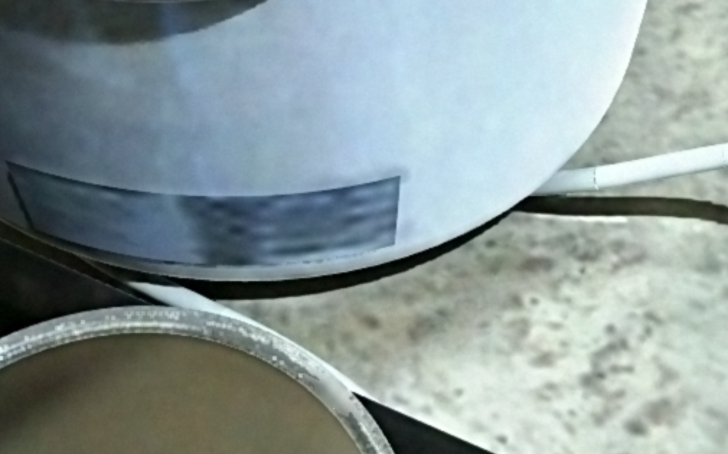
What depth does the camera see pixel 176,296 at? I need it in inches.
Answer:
Roughly 13.7 inches.
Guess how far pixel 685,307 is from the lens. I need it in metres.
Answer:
Looks like 0.353 metres.
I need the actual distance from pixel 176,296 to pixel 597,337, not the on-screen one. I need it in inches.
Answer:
Looks like 5.2 inches.
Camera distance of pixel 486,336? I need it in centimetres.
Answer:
Roughly 34.9 centimetres from the viewpoint.
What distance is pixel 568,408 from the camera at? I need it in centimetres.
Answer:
Somewhere near 33.5 centimetres.
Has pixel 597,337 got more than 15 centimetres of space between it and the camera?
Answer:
Yep
